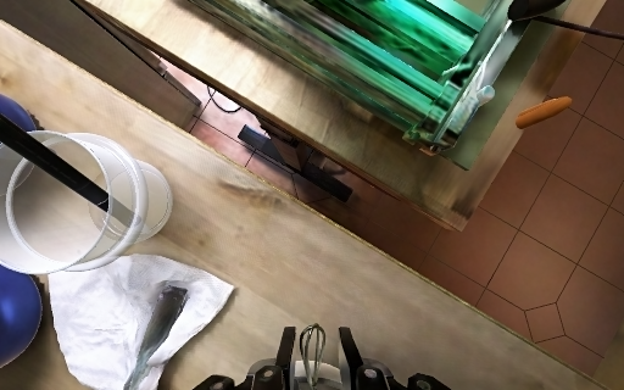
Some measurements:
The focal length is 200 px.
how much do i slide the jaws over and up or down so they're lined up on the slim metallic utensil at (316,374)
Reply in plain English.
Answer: The offset is 0.0 centimetres left and 2.0 centimetres down.
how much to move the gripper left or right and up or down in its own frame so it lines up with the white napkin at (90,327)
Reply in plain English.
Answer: In the gripper's frame, pointing the fingers straight at the white napkin at (90,327) calls for a shift of 20.3 centimetres left and 1.9 centimetres down.
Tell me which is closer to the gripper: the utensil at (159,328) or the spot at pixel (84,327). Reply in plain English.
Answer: Closest is the utensil at (159,328).
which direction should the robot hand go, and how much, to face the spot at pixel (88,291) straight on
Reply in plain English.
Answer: Roughly 20.7 centimetres left and 1.2 centimetres up.
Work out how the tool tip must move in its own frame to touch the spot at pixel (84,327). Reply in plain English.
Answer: In the gripper's frame, the offset from the fingertips to the spot at pixel (84,327) is 20.9 centimetres left, 1.9 centimetres down and 6.3 centimetres forward.
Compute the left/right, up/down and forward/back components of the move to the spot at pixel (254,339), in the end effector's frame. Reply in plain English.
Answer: In the gripper's own frame, the offset from the fingertips to the spot at pixel (254,339) is 5.6 centimetres left, 3.1 centimetres down and 6.8 centimetres forward.
